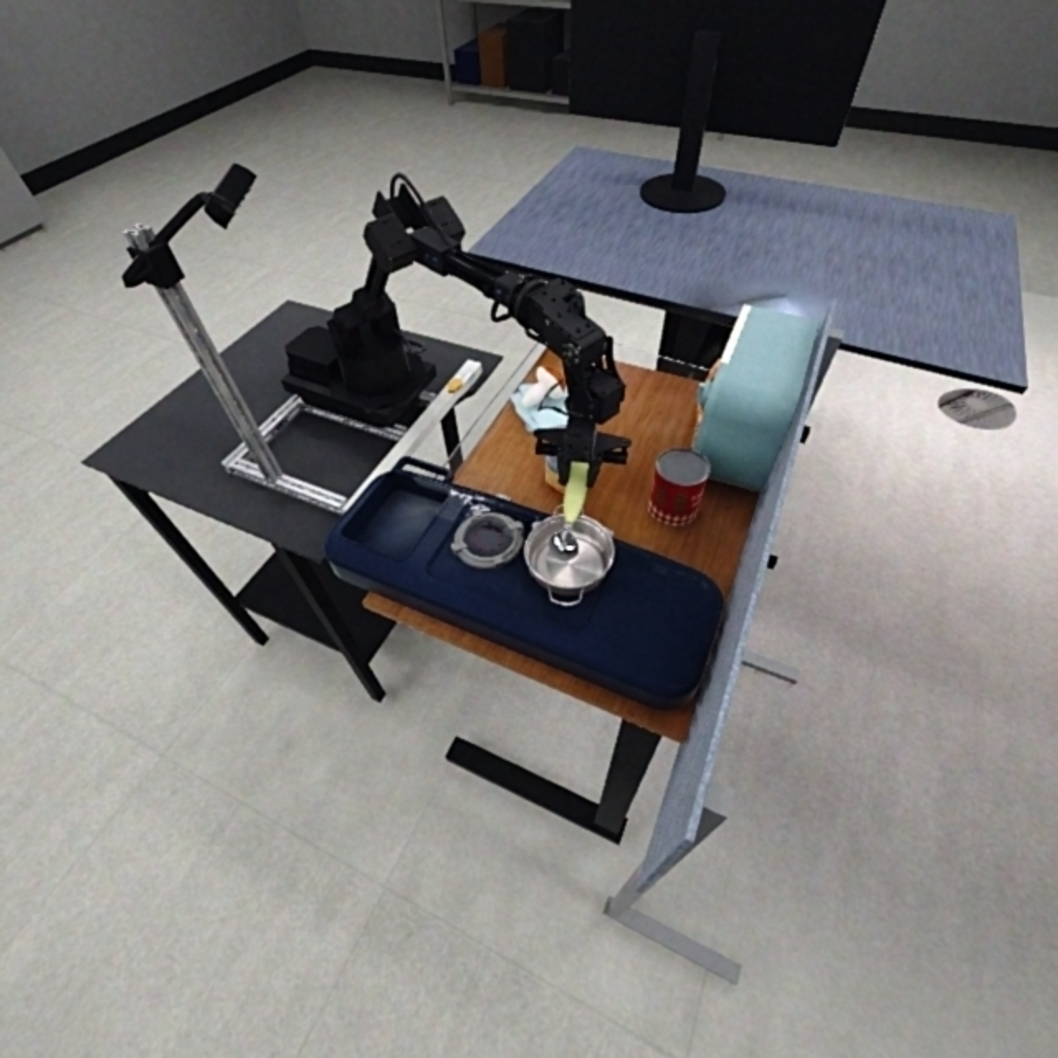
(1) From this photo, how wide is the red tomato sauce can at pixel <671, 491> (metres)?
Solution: 0.064
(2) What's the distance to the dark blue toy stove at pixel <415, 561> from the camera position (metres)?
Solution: 0.697
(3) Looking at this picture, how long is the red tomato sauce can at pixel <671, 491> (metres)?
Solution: 0.103
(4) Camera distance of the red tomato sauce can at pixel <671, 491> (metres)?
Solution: 0.722
